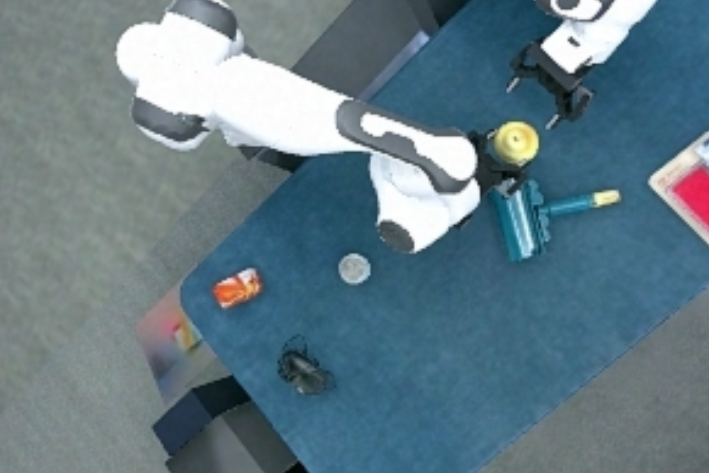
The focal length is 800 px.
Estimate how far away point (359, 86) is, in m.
2.456
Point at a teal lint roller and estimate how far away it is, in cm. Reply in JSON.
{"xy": [512, 213], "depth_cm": 154.3}
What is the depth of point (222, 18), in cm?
110.7
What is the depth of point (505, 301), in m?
1.591
